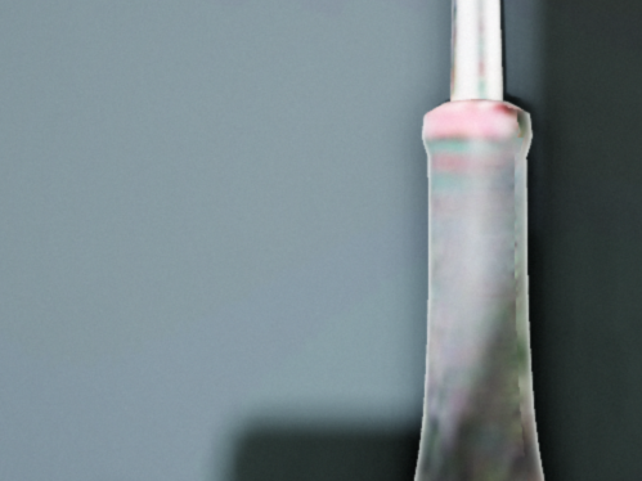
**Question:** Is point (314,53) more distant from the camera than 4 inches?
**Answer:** yes

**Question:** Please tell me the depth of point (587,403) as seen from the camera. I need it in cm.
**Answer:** Looks like 14.0 centimetres.

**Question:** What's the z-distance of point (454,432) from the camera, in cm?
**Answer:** Roughly 13.0 centimetres.

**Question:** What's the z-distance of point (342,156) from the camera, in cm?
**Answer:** The depth is 14.4 centimetres.

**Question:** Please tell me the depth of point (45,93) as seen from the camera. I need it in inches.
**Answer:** Around 5.8 inches.

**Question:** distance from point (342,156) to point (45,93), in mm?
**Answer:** Approximately 31 millimetres.

